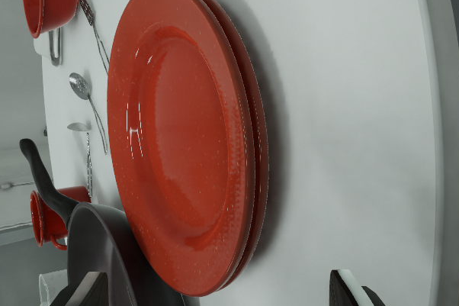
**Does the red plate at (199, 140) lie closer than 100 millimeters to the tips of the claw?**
No

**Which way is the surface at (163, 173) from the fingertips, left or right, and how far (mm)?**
Centering the tool tip on the surface at (163, 173) calls for a sideways translation of 57 millimeters left.

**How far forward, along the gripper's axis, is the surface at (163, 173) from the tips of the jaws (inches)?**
Only counting the approach direction, the surface at (163, 173) is forward of the fingertip plane by 8.6 inches.

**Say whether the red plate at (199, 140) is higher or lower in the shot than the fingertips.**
The red plate at (199, 140) is higher in the shot.

